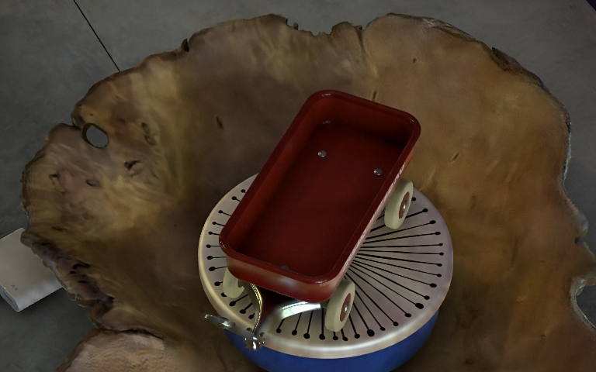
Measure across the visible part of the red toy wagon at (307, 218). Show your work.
True size ≈ 5.0 cm
Edges: (249, 186), (359, 248)
Size in pixels = √((359 - 249)² + (248 - 186)²) = 126 px
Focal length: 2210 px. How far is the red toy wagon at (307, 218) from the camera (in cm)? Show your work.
Distance from the camera = focal length · true size / size in pixels = 2210 · 5.0 / 126 = 87.7 cm
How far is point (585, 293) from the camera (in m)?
0.946
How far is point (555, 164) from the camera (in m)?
0.935
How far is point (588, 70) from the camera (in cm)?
104.3
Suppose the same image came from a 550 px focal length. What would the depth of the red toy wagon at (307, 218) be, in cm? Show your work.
Distance from the camera = focal length · true size / size in pixels = 550 · 5.0 / 126 = 21.8 cm
